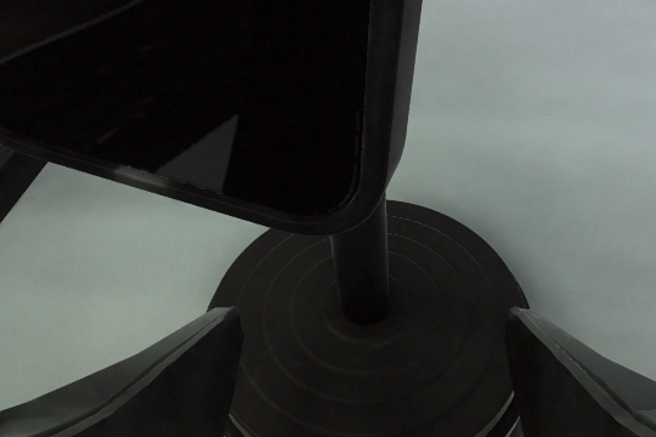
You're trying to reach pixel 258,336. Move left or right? Left.
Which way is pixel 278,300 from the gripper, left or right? Left.
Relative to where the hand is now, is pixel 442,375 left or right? Right.
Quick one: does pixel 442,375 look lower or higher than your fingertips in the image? Lower.
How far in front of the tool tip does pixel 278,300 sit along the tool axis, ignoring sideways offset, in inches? 1.3 inches.
